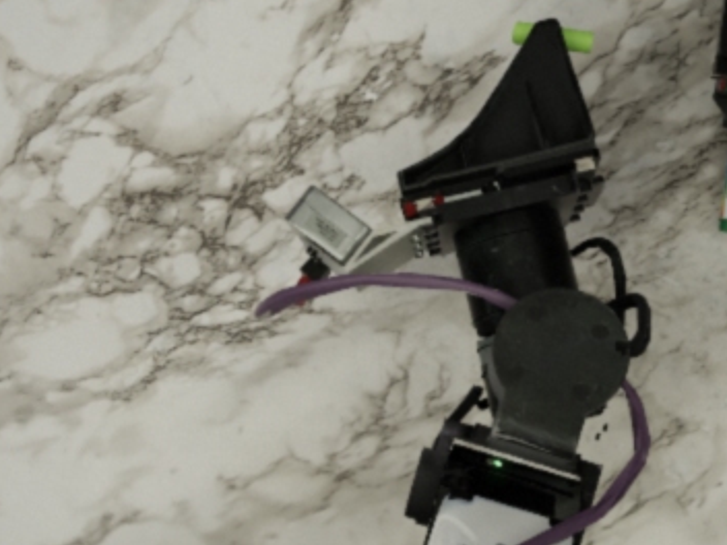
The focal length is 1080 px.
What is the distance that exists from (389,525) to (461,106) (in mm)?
283

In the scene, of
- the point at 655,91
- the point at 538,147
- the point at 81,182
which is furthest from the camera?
the point at 81,182

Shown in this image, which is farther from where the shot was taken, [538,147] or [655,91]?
[655,91]

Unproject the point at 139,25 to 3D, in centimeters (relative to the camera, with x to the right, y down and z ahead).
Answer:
(-15.7, -17.2, 75.9)

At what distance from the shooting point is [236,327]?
73.8 cm

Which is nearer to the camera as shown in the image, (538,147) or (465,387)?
(538,147)

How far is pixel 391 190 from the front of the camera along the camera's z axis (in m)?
0.73

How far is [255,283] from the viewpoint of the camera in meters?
0.74

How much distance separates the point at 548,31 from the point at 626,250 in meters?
0.19

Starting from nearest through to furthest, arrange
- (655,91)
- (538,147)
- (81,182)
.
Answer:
1. (538,147)
2. (655,91)
3. (81,182)

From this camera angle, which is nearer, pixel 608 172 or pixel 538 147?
pixel 538 147

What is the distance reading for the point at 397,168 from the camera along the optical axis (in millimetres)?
729

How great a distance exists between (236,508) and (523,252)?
1.003 feet

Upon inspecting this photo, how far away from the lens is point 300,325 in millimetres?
732

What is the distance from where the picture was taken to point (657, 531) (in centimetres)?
69.3

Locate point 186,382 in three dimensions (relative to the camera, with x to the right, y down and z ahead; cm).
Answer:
(-12.2, 7.6, 74.0)

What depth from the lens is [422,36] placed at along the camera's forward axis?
0.73 meters

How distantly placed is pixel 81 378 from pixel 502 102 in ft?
1.19

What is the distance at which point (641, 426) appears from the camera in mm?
500

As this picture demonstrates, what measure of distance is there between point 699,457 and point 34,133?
503 millimetres

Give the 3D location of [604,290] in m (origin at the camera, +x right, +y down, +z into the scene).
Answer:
(0.155, 0.012, 0.706)

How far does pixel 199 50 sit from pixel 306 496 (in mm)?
316

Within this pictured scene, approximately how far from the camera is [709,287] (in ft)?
2.29
